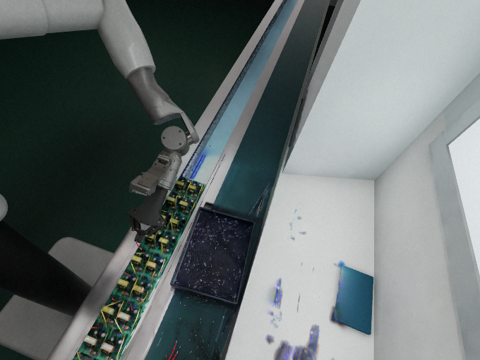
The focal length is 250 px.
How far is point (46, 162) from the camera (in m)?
1.763
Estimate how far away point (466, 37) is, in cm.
56.2
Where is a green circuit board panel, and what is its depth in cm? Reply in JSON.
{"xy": [152, 254], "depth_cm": 68.0}
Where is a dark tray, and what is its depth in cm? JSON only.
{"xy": [223, 215], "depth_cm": 72.2}
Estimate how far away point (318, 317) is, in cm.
69.7
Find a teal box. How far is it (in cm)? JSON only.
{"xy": [359, 302], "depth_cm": 71.8}
